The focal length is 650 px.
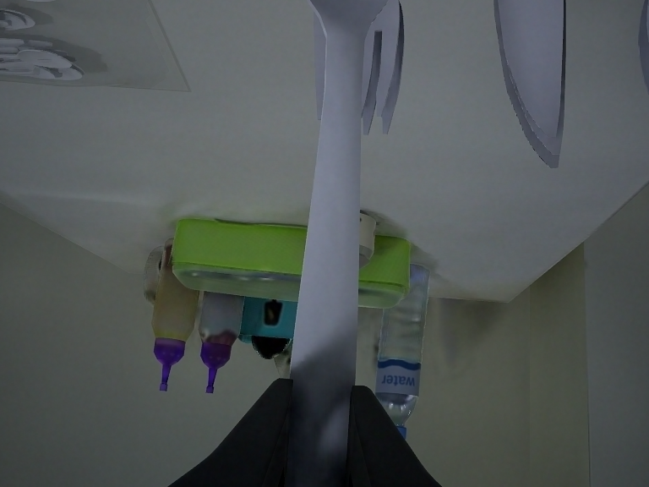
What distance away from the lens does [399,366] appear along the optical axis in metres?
0.868

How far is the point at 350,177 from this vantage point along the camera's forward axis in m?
0.115

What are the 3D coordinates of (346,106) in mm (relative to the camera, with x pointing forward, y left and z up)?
(117, -4, 25)

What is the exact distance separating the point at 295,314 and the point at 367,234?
280mm

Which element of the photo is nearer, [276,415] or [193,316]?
[276,415]

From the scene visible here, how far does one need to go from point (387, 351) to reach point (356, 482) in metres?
0.804

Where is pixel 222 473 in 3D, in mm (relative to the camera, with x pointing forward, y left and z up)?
(74, 12, -26)

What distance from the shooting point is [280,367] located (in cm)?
96.7

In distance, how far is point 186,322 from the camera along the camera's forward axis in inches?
34.55

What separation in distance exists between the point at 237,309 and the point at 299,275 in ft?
0.492

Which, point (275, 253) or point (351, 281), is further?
point (275, 253)

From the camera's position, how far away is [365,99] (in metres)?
0.171

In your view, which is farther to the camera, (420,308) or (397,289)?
(420,308)

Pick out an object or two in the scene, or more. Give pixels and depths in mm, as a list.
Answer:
- white knives (541, 30): 166 mm
- green box (198, 244): 802 mm
- squeeze bottle (171, 348): 867 mm

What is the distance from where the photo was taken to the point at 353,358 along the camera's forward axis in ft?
0.371

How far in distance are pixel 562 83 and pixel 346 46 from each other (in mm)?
77

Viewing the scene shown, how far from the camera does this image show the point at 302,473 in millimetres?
110

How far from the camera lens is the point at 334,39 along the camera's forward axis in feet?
0.391
